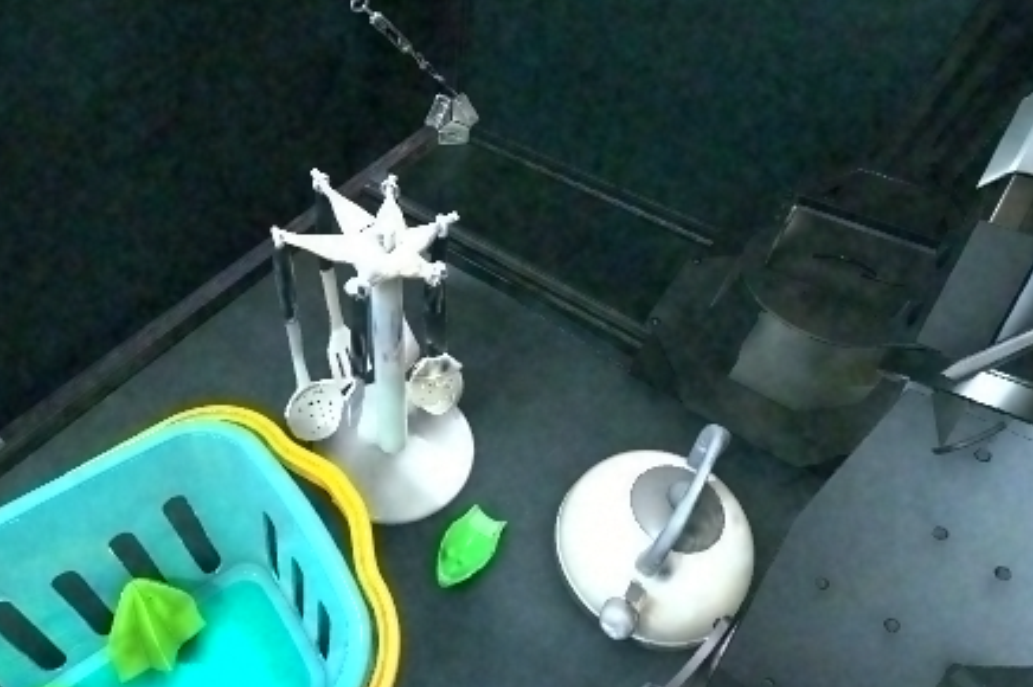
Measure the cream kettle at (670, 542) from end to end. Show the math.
Actual size ≈ 12.1 cm
Opposite edges: (558, 568), (748, 525)
Size in pixels = sqrt((748 - 558)^2 + (568 - 525)^2) = 195 px
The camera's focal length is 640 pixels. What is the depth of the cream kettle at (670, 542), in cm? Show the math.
Depth = focal length * actual size / size in pixels = 640 * 12.1 / 195 = 39.7 cm
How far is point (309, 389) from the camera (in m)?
0.45
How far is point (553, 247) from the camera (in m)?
0.65
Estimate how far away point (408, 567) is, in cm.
43.4
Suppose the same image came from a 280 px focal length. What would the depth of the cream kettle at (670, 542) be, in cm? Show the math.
Depth = focal length * actual size / size in pixels = 280 * 12.1 / 195 = 17.4 cm
